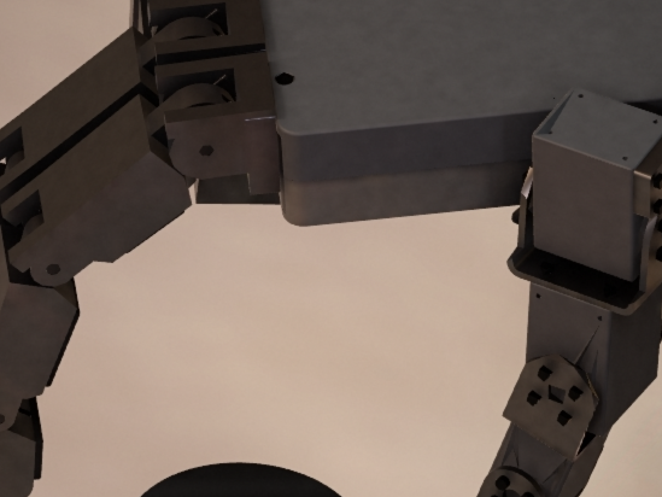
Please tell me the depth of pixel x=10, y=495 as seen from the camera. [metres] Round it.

About 1.3 metres.

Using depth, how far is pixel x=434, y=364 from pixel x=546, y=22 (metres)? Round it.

About 0.7 metres.

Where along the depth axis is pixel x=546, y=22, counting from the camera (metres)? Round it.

About 1.3 metres.

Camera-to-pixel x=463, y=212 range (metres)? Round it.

About 2.1 metres.

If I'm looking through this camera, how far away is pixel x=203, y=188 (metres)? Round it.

About 1.3 metres.

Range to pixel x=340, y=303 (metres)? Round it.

About 2.0 metres.

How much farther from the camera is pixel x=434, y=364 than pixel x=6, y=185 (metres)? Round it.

About 0.7 metres.

